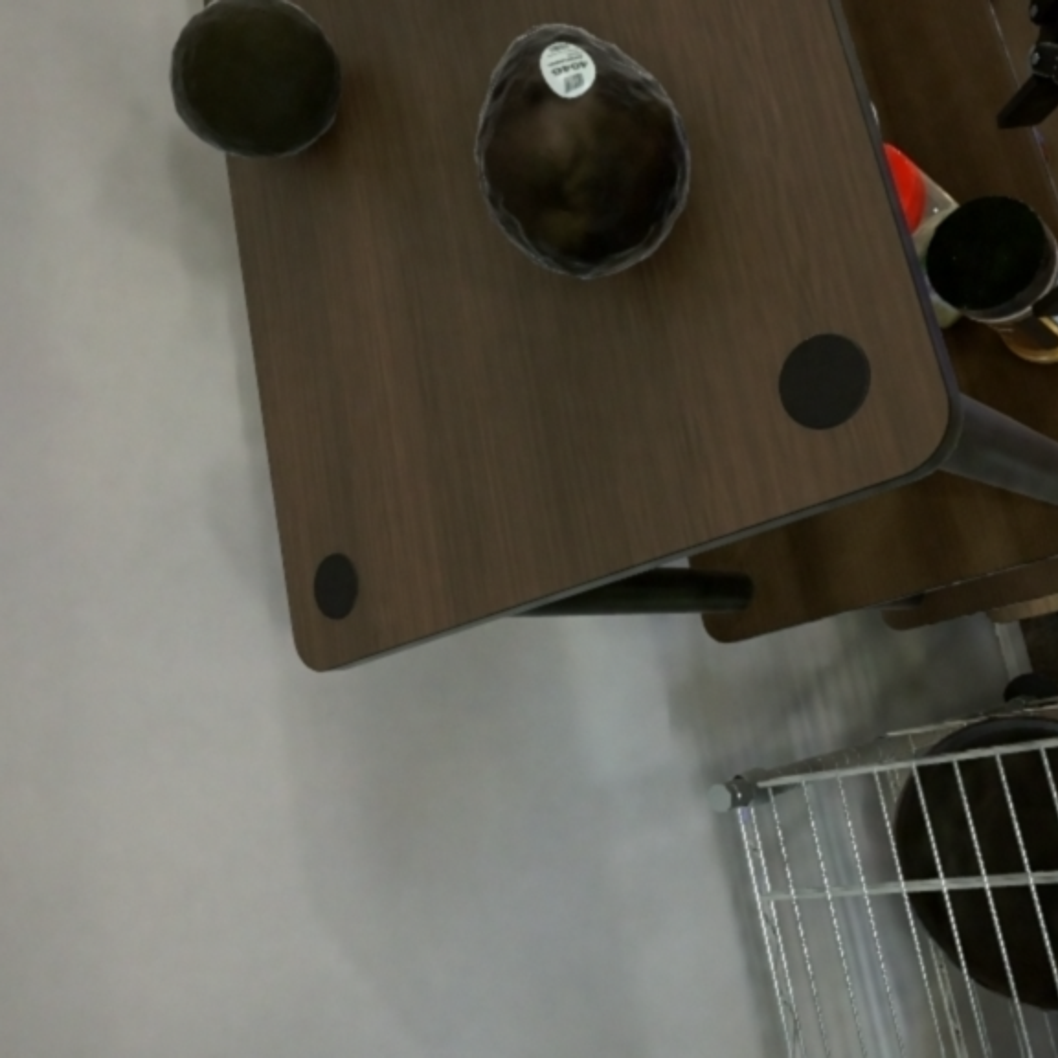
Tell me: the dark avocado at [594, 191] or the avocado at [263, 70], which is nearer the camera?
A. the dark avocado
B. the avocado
A
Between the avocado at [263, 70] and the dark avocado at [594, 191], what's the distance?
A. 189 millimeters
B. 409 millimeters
A
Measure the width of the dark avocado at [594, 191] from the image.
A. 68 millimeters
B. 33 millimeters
A
